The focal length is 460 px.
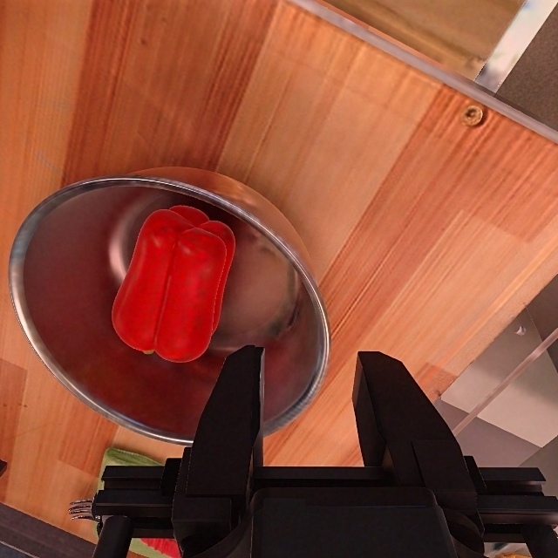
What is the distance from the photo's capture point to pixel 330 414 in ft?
0.777

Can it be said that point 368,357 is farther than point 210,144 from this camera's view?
No

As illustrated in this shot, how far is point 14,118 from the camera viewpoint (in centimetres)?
18.5

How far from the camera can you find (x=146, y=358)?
0.711 feet

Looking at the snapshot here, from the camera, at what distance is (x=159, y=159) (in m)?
0.183

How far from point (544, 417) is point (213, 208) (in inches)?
24.19

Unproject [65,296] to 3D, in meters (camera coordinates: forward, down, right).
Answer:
(0.192, 0.007, -0.089)

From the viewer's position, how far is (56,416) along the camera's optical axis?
0.281 meters

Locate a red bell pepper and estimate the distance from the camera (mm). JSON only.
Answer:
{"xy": [185, 258], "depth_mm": 161}

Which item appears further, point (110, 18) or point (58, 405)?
point (58, 405)

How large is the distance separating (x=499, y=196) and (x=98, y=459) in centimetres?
27.8

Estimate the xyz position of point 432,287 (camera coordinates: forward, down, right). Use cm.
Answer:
(18.9, 0.3, 6.3)

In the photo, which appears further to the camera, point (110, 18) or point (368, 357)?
point (110, 18)

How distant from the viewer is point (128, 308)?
17.3 cm

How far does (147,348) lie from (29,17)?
12.8 cm

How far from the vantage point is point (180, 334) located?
0.563 feet

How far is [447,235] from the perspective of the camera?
17.6 cm
